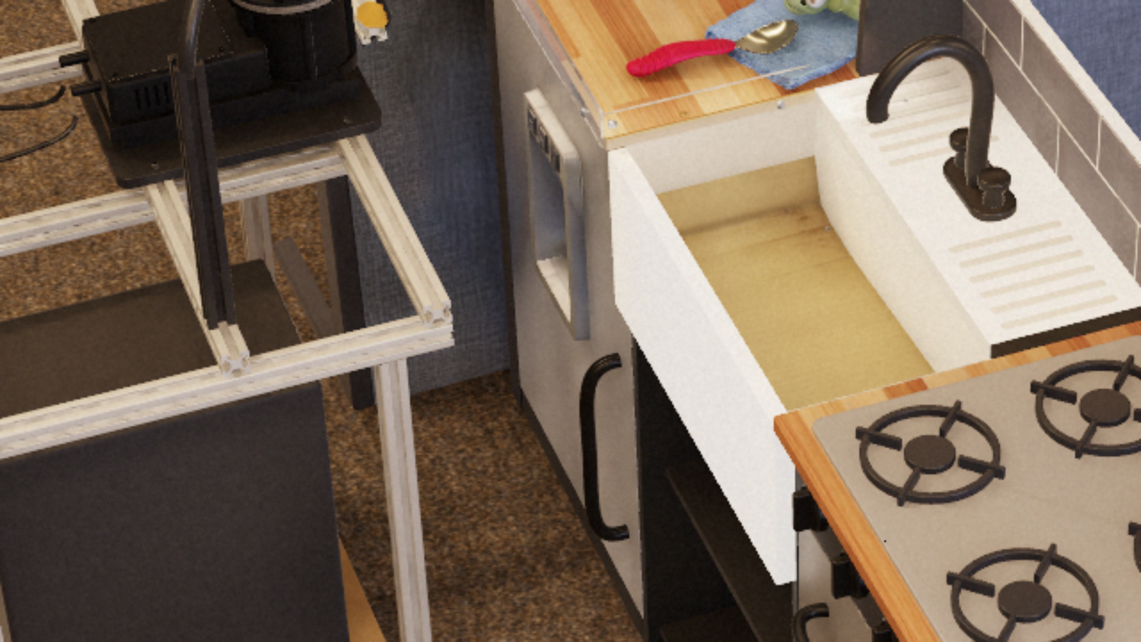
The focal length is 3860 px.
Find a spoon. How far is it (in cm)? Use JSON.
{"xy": [765, 41], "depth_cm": 287.7}
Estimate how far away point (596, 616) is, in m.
3.183
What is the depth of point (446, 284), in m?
3.361
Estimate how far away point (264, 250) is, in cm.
312.7
